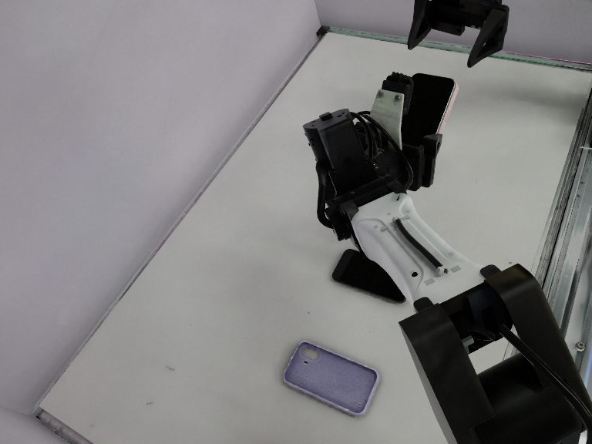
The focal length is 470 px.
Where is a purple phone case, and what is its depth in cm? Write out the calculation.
Position in the image: (338, 370)
Edge pixels: (289, 360), (373, 395)
Size in pixels = √((373 - 289)² + (395 - 360)²) = 91 px
Actual size ≈ 15.6 cm
Depth = focal length · actual size / size in pixels = 470 · 15.6 / 91 = 80.6 cm
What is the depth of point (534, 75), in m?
1.087
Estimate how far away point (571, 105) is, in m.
1.016
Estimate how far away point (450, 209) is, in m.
0.916
